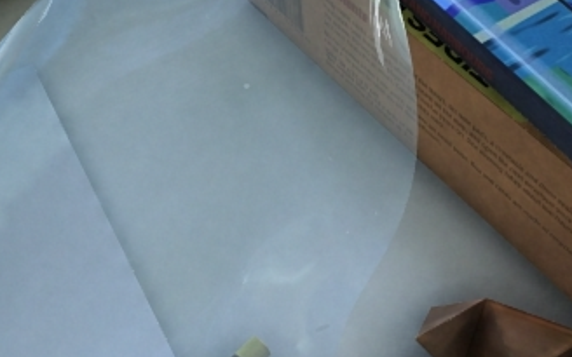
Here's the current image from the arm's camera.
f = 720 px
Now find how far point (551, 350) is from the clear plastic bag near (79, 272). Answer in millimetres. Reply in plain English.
129 millimetres or so.
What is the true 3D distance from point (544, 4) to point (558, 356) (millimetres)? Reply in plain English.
106 millimetres or so.
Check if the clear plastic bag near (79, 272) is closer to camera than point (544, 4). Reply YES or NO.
YES.
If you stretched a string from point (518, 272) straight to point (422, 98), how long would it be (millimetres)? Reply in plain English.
Just about 67 millimetres.
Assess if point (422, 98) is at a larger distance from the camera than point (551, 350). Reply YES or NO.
YES.
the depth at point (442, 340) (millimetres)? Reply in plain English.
I'd estimate 206 millimetres.
